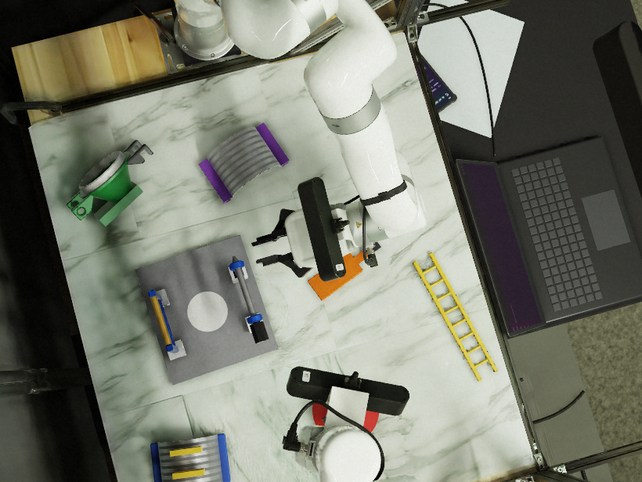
Input: What's the additional depth of the laptop near x=528, y=209 compared with the hopper near x=110, y=184, in cm? Roughly is fine.
Output: 33
Input: How far does the camera sit from the ladder near x=482, y=346, in cm? Roughly is fine.
Output: 189
Input: Which is the closer of the two, point x=422, y=45 or the ribbed curved panel near x=250, y=159?
Output: ribbed curved panel near x=250, y=159
Input: From the camera, how far is the curved wall panel near x=188, y=454, in cm? Roughly is fine.
Output: 179
